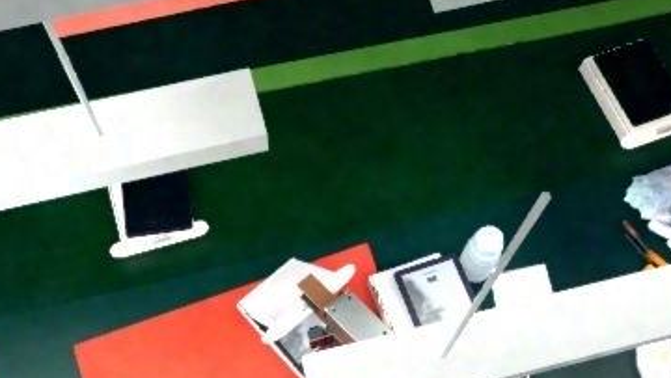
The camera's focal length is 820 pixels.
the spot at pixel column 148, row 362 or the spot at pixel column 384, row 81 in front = spot at pixel column 148, row 362
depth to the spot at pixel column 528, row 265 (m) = 1.42
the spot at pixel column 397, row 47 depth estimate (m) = 1.60
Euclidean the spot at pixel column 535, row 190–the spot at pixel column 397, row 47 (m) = 0.38
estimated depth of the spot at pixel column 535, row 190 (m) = 1.49
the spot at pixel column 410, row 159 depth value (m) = 1.51
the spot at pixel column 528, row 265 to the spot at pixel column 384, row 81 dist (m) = 0.44
